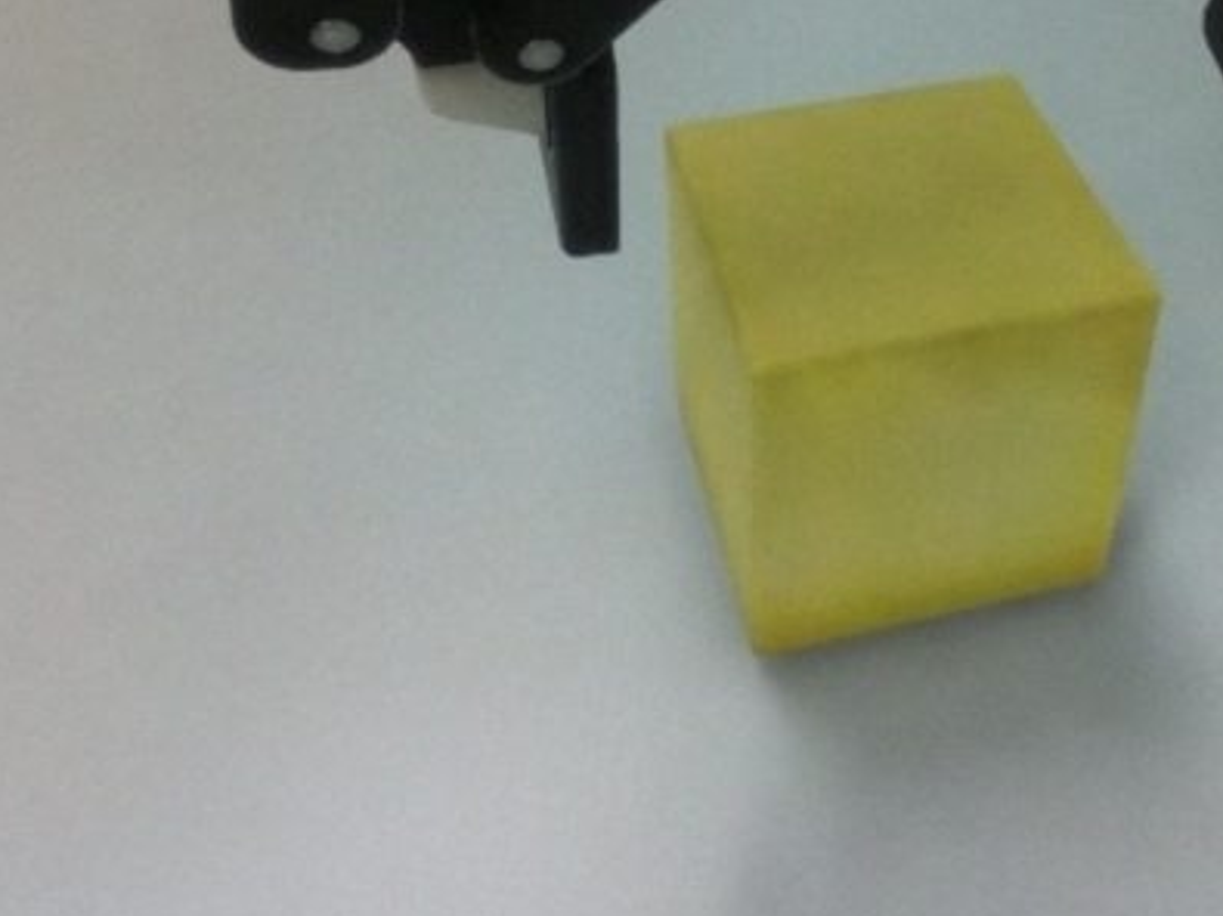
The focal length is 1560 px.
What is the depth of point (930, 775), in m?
0.230
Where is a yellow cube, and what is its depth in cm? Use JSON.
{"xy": [859, 425], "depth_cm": 21.7}
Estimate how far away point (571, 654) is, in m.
0.245
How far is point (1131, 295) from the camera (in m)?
0.217
